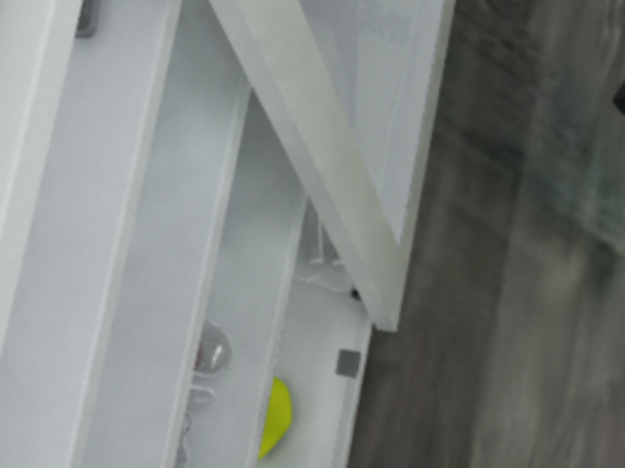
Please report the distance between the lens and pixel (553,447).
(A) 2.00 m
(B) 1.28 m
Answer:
A
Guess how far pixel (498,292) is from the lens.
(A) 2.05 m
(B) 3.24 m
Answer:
A
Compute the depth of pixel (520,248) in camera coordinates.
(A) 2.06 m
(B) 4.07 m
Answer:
A
